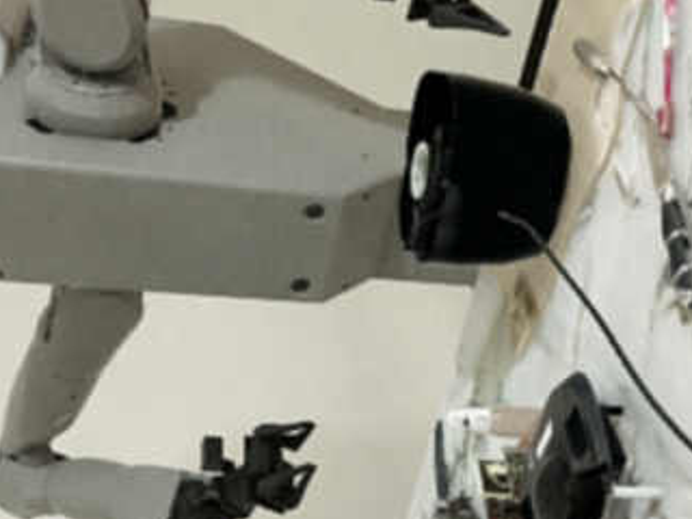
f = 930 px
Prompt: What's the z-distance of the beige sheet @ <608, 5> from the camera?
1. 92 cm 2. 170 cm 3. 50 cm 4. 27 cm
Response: 1.

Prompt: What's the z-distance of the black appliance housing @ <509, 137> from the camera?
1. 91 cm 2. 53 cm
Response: 1.

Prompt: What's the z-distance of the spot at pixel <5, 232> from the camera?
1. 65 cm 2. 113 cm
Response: 2.

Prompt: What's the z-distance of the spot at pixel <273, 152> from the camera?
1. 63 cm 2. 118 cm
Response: 2.

